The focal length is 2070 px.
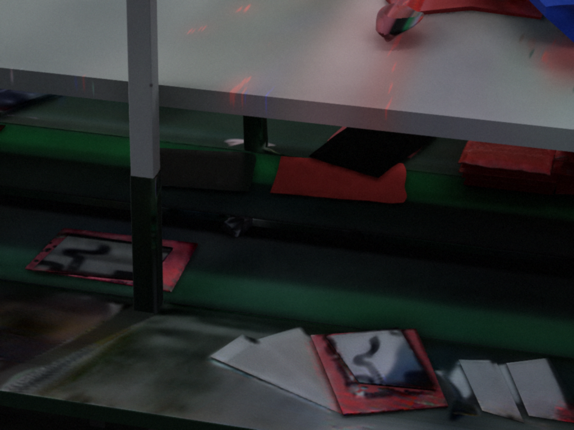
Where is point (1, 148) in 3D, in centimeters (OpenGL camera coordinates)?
(-63.8, 15.0, -462.8)

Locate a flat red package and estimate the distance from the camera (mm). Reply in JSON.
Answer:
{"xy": [373, 402], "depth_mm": 3712}

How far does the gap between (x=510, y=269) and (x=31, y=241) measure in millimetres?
984

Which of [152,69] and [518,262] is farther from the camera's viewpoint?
[518,262]

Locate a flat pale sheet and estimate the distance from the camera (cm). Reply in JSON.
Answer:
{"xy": [299, 362], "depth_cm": 384.1}

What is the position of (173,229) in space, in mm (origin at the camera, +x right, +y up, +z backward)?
(-236, -30, -4302)

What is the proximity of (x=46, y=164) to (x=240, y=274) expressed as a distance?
0.647 m

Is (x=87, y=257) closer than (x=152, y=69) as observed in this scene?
No

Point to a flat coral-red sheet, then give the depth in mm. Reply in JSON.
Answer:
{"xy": [339, 183], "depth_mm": 4439}

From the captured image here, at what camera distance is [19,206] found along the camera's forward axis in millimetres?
4399

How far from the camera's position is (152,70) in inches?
148.24

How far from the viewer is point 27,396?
148.18 inches

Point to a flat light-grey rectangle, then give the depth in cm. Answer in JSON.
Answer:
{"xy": [536, 395], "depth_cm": 373.1}

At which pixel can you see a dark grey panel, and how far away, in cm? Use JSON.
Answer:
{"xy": [190, 166], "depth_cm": 451.7}

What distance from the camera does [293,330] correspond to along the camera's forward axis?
3942 mm

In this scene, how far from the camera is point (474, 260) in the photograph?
4187mm

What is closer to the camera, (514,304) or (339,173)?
(514,304)

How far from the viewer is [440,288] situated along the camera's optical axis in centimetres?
407.5

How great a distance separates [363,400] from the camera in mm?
3719

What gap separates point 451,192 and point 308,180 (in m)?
0.309

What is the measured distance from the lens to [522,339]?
3.903 m

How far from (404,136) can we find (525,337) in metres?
0.840
